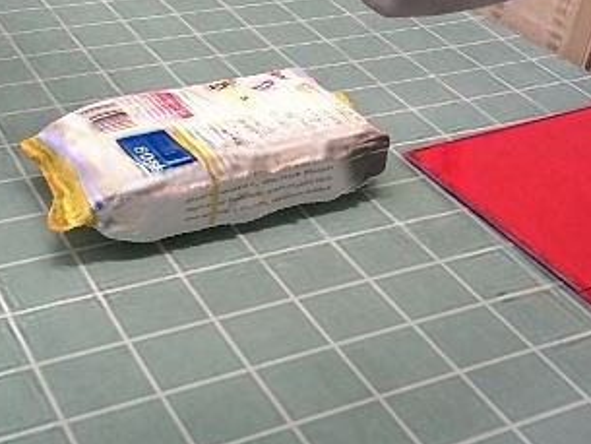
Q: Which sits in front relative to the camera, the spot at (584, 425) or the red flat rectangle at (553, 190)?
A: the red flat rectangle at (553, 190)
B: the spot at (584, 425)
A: B
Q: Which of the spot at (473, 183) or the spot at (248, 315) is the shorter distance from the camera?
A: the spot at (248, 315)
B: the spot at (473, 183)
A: A
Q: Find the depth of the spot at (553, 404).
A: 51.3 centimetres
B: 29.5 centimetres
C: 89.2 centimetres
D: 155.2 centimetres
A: A
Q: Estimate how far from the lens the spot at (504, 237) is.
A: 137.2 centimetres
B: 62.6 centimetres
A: B
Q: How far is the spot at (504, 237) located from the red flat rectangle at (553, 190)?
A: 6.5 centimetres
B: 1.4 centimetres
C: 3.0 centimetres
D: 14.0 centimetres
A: A
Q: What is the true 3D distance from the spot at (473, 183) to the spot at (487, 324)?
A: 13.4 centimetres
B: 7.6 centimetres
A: A
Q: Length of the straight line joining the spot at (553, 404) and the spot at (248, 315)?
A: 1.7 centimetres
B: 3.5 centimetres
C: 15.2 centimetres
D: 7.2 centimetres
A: C
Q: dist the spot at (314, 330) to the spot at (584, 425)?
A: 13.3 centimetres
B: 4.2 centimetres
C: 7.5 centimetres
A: A
